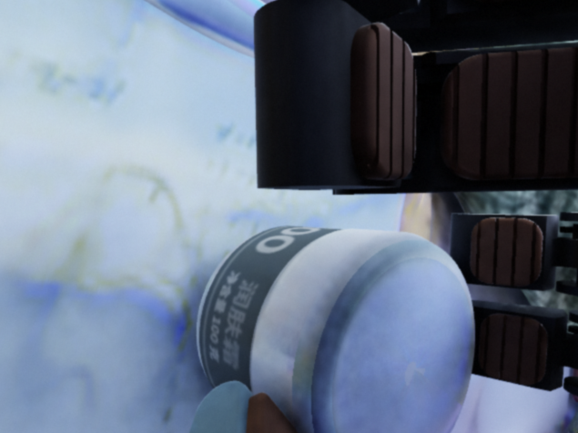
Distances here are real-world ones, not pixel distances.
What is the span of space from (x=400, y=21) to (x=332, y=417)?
72 millimetres

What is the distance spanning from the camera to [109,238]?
12.0cm

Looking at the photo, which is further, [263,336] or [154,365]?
[154,365]

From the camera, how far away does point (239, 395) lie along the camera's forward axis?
3.19 inches

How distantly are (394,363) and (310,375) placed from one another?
0.02 meters

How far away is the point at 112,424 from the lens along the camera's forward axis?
118 mm

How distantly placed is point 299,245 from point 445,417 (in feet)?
0.19

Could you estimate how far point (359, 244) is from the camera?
0.10 meters

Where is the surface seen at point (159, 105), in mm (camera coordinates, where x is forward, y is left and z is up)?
(128, 40, 34)

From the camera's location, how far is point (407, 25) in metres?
0.06

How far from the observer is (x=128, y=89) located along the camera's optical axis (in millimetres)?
122

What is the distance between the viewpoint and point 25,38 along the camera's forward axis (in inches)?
4.11

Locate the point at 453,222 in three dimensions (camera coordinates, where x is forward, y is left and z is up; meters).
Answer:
(0.123, -0.047, -0.002)

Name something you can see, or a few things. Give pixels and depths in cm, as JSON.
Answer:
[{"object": "short white cylindrical container", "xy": [237, 321], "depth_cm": 10.4}]

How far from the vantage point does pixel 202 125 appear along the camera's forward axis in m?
0.14

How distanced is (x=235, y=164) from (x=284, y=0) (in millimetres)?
104

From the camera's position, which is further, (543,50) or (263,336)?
(263,336)

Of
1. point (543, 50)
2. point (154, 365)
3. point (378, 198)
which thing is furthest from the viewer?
point (378, 198)
